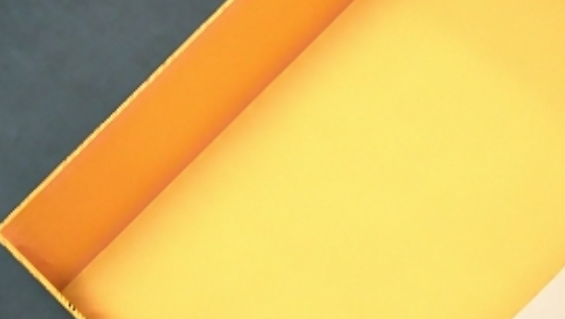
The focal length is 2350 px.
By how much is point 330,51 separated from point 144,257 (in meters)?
0.080

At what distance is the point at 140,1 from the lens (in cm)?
71.3

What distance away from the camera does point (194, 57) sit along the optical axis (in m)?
0.650

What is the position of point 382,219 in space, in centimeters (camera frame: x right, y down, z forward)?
(2.7, 1.6, 63.9)

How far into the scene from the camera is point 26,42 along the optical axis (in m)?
0.722

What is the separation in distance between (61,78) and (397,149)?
11.7cm

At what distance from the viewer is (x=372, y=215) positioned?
2.103 feet

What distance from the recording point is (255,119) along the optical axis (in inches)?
26.47

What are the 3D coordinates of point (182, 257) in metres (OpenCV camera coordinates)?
(-0.028, 0.027, 0.658)

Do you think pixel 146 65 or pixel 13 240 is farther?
pixel 146 65

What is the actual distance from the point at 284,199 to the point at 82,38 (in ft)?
0.322

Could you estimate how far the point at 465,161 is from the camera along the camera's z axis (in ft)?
2.095

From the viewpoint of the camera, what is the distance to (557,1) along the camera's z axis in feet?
2.145

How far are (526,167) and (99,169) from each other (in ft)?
0.386

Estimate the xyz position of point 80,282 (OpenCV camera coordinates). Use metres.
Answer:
(-0.057, 0.035, 0.666)

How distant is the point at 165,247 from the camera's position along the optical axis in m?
0.662

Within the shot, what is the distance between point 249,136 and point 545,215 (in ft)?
0.313

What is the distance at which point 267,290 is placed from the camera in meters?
0.642

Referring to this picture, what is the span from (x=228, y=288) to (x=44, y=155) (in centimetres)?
8.3
